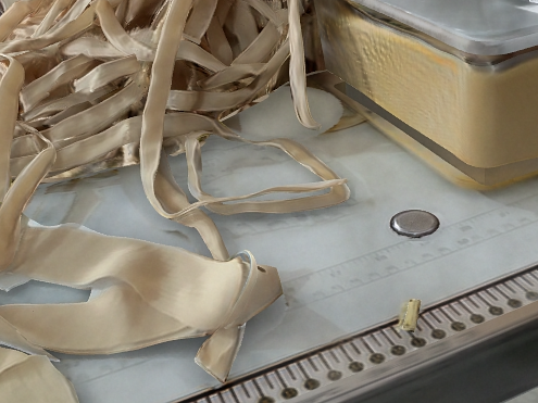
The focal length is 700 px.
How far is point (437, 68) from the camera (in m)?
0.372
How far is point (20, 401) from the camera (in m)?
0.275
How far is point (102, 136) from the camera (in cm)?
44.1
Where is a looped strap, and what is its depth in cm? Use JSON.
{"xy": [336, 199], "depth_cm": 38.8}
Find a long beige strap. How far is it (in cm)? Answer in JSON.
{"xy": [177, 25], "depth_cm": 44.8}
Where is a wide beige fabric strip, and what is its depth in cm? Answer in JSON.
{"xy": [122, 313], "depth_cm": 31.1}
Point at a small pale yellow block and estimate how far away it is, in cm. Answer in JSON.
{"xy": [411, 325], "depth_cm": 29.4}
